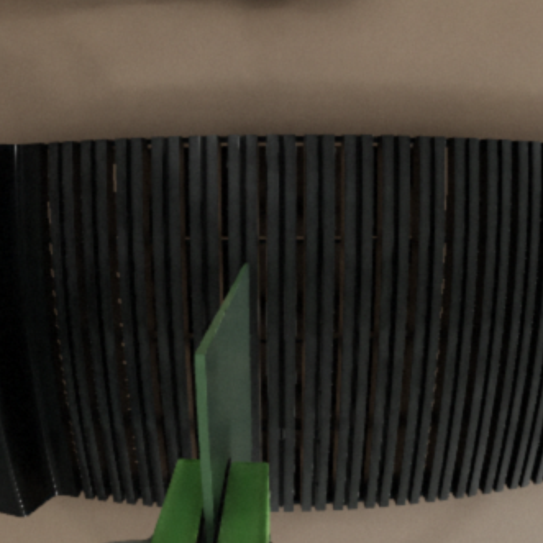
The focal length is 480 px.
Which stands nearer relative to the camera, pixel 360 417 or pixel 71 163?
pixel 71 163

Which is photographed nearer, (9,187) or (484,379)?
(9,187)

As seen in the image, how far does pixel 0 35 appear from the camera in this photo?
20.3 centimetres

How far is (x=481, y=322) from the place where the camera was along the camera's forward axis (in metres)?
0.201

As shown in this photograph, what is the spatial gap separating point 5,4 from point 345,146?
7.56 inches

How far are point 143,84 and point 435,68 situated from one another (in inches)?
5.47

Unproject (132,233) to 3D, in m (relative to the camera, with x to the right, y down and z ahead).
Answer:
(-0.059, -0.015, 0.199)

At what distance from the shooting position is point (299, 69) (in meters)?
0.207

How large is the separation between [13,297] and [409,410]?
0.185 meters

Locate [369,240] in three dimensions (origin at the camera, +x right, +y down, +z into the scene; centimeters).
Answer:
(4.0, -1.2, 19.5)

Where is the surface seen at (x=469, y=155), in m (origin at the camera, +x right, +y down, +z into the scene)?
(0.084, -0.048, 0.188)

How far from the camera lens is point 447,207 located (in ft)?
0.656

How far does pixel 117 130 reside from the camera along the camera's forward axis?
0.697 ft

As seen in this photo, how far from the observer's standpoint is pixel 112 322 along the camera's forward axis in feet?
0.664

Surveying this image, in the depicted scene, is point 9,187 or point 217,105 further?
point 217,105

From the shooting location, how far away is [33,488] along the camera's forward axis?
205mm

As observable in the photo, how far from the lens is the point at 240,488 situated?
3.27 inches

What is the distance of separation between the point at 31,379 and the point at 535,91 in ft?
0.932

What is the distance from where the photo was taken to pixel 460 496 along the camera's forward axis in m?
0.219

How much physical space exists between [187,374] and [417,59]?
18.0 cm

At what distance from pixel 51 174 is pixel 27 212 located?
0.021 m
